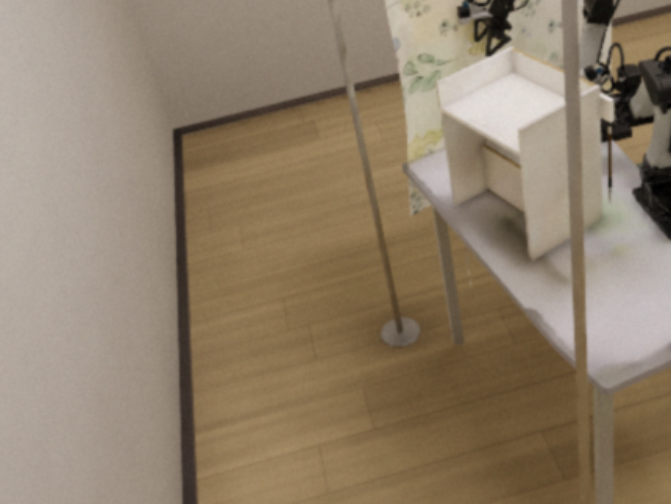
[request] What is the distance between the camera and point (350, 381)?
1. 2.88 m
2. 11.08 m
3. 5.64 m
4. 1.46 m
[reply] 1. 2.88 m
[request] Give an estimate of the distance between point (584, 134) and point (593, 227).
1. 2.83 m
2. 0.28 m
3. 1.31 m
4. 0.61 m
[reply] 2. 0.28 m
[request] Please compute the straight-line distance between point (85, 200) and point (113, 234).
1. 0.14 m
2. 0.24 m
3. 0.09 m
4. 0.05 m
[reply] 2. 0.24 m
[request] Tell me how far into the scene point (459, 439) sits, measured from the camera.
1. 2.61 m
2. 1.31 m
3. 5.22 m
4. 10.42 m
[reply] 1. 2.61 m
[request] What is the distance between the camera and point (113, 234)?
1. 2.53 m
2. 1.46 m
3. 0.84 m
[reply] 1. 2.53 m
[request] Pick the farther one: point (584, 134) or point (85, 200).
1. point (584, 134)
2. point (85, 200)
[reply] 2. point (85, 200)
